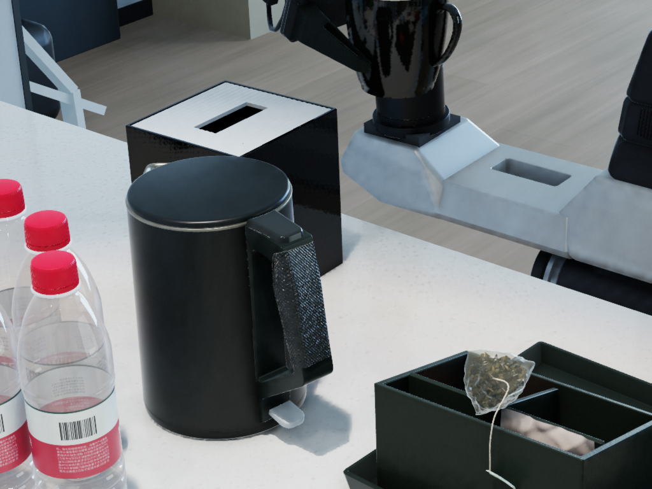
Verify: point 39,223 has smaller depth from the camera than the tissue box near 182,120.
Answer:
yes
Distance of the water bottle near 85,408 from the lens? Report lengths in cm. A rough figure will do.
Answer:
105
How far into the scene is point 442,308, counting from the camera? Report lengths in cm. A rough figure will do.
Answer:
136
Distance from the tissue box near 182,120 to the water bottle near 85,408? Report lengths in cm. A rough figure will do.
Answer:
39
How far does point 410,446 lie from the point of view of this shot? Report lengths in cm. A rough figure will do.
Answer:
108
